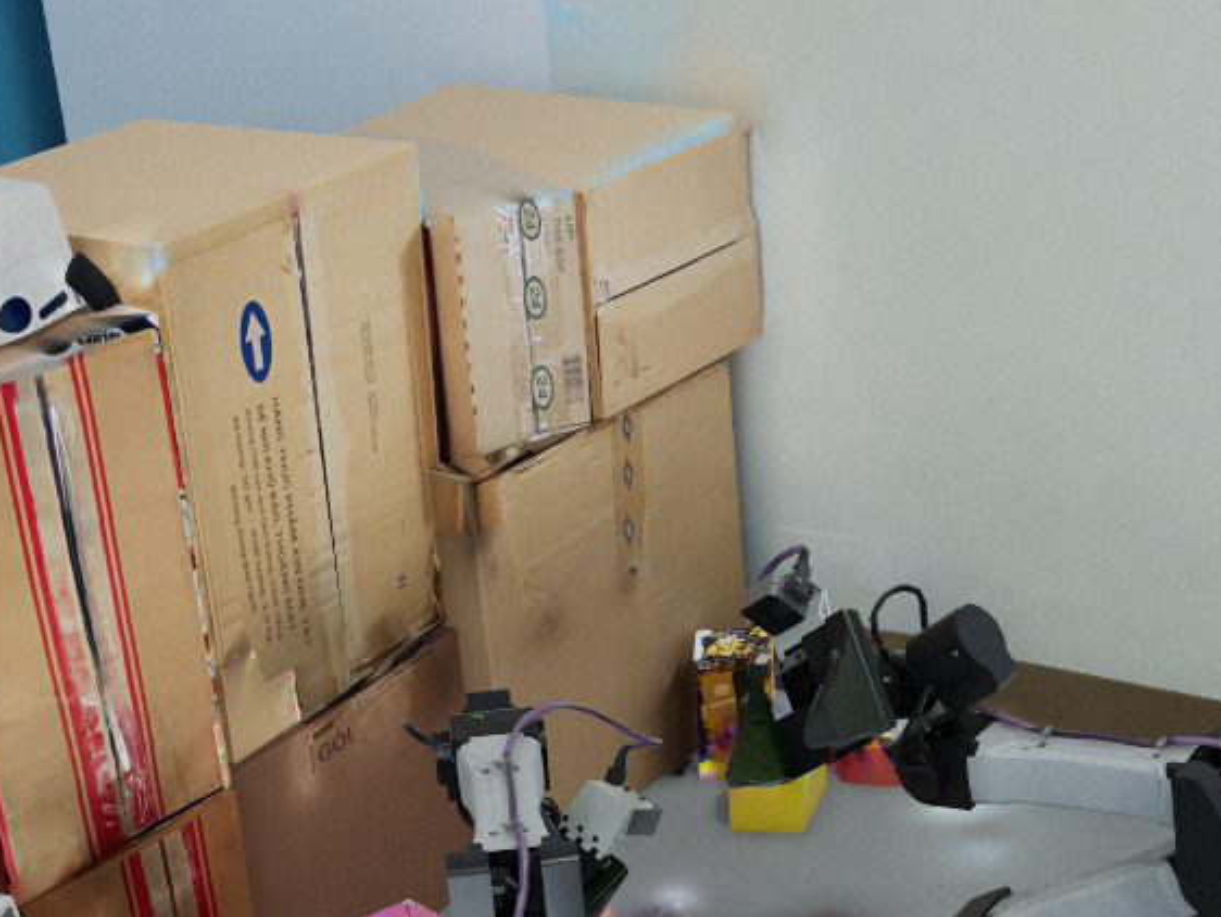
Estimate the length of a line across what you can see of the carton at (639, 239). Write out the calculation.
Real size ≈ 37.0 cm
Edge pixels: (510, 89), (734, 349)
Size in pixels = √((734 − 510)² + (349 − 89)²) = 343 px
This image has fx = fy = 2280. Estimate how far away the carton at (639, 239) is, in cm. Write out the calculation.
Depth = focal length × real size / size in pixels = 2280 × 37.0 / 343 = 245.9 cm
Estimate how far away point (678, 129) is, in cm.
224.3
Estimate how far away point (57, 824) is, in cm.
183.2
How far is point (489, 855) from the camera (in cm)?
156.3
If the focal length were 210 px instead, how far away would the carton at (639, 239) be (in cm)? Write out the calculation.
Depth = focal length × real size / size in pixels = 210 × 37.0 / 343 = 22.7 cm
